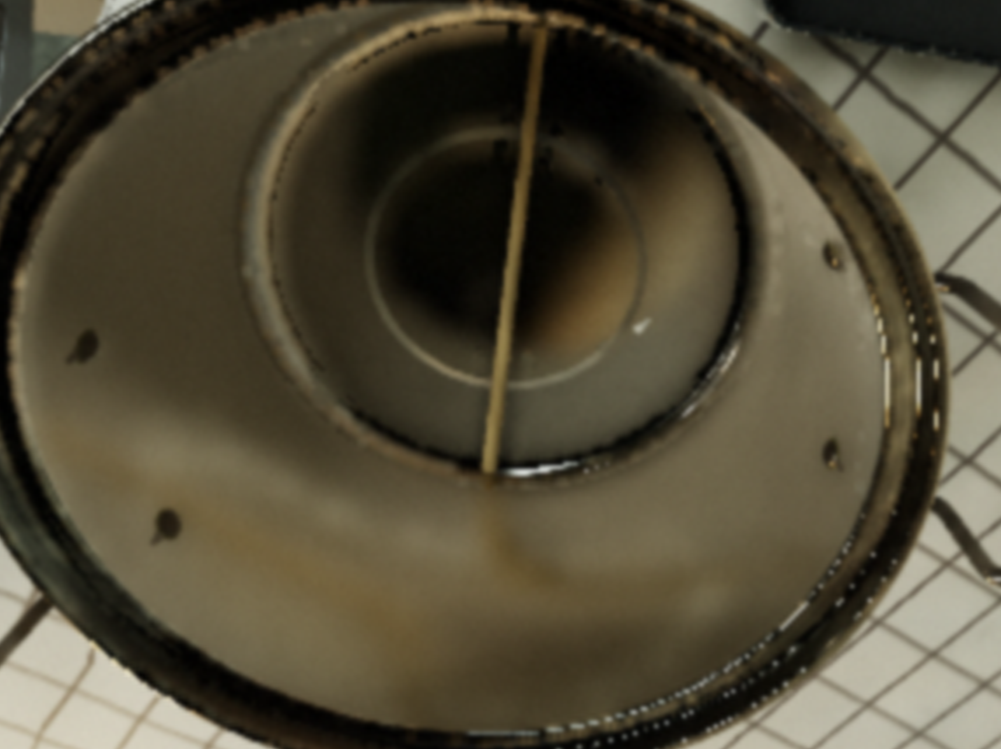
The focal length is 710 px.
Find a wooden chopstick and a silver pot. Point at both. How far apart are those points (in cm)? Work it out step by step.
Wooden chopstick: pixel (495, 432), depth ≈ 30.1 cm
Silver pot: pixel (649, 540), depth ≈ 26.4 cm
Difference in the image plane ≈ 6.9 cm
Depth difference = 30.1 - 26.4 = 3.7 cm
Straight-line distance = √(difference in the image plane² + depth difference²) = √(6.9² + 3.7²) = 7.8 cm
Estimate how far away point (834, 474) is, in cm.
19.7
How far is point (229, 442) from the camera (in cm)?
24.7
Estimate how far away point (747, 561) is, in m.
0.22
